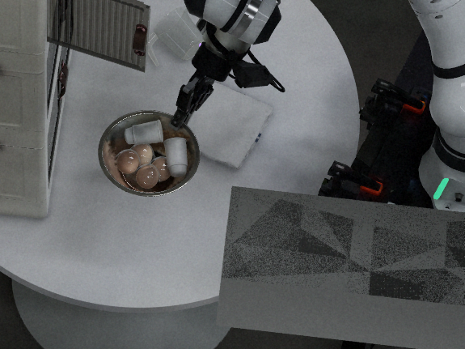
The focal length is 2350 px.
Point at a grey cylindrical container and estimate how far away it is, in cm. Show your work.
Pixel: (175, 149)
Edge pixels: (174, 137), (176, 177)
Span in pixels = √((176 - 174)² + (177 - 137)²) = 40 px
True span ≈ 7.5 cm
Distance = focal length × true span / span in pixels = 2350 × 7.5 / 40 = 440.6 cm
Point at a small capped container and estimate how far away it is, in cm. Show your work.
Pixel: (148, 130)
Edge pixels: (124, 137), (162, 130)
Span in pixels = √((162 - 124)² + (137 - 130)²) = 39 px
True span ≈ 7.3 cm
Distance = focal length × true span / span in pixels = 2350 × 7.3 / 39 = 439.9 cm
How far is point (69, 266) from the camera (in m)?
4.62
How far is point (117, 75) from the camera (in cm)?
485.1
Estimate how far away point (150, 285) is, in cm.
461.0
